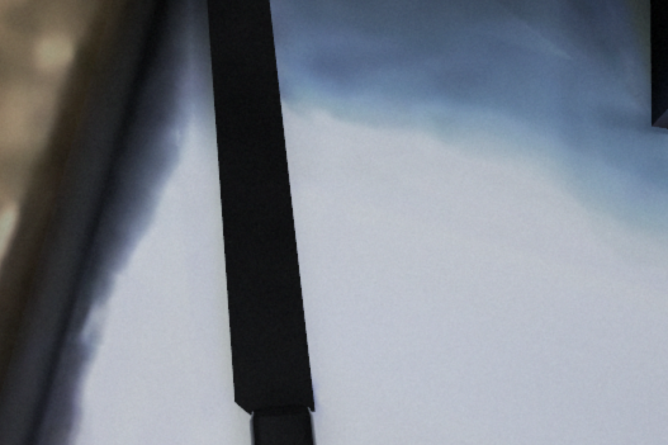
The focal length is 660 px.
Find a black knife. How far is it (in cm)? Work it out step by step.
Position in the image: (265, 174)
Endpoints: (228, 305), (302, 297)
Apparent size = sqrt((302 - 228)**2 + (305 - 297)**2) = 74 px
True size ~ 2.4 cm
Distance = focal length * true size / apparent size = 660 * 2.4 / 74 = 21.4 cm
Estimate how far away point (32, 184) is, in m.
0.187
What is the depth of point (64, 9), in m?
0.209
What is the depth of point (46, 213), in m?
0.184
